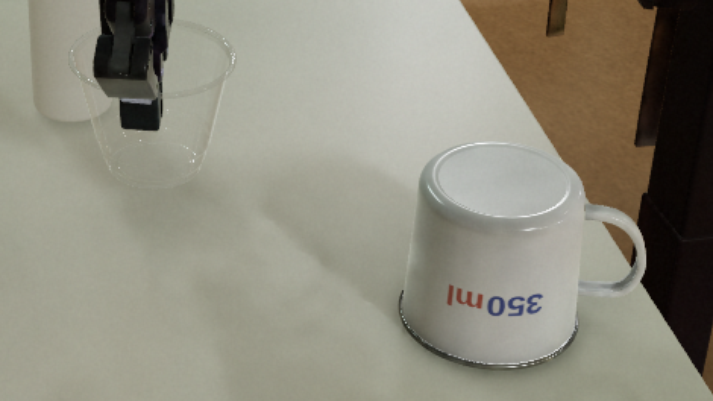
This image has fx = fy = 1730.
[request] Width of the white mug please. Report lengths in m.
[reply] 0.125 m
